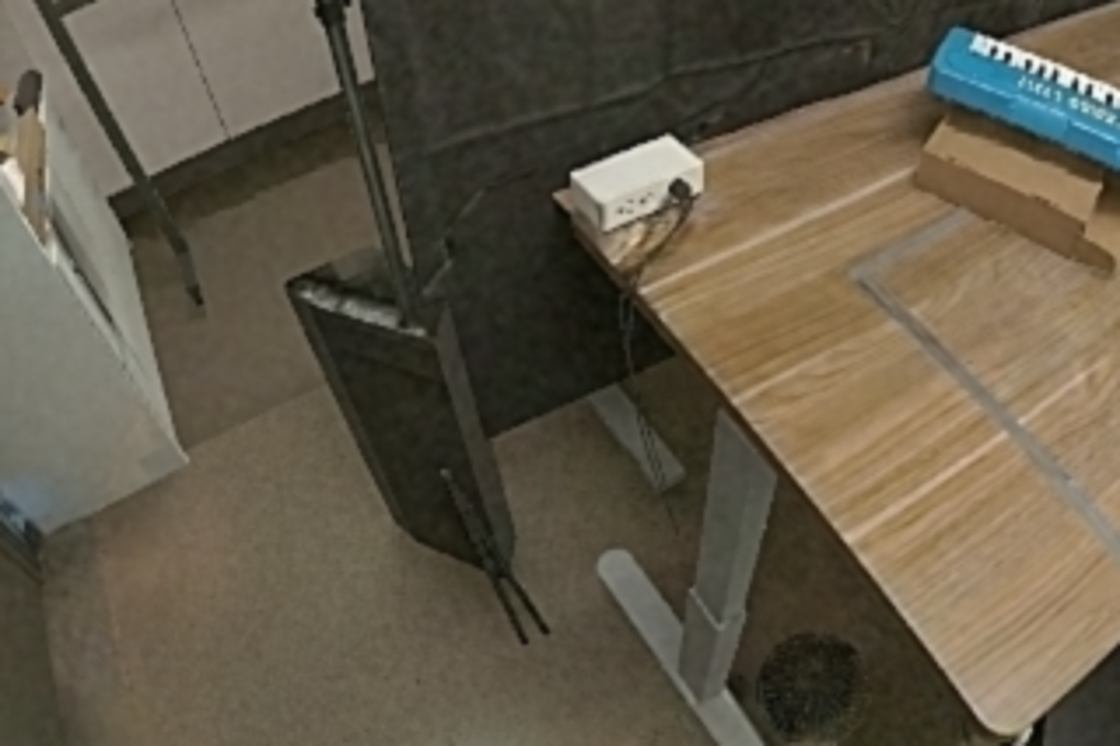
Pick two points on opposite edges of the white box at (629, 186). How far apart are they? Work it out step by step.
Physical size ~ 14.9 cm
Edges: (580, 206), (699, 158)
Size in the image = sqrt((699 - 580)**2 + (206 - 158)**2) = 128 px
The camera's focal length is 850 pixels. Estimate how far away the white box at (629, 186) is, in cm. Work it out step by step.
Distance from the camera = focal length * physical size / size in the image = 850 * 14.9 / 128 = 98.9 cm
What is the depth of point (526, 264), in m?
1.162
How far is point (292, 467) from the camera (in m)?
1.902
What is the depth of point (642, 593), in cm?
154.1
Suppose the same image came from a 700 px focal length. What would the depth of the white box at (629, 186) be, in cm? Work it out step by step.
Distance from the camera = focal length * physical size / size in the image = 700 * 14.9 / 128 = 81.5 cm
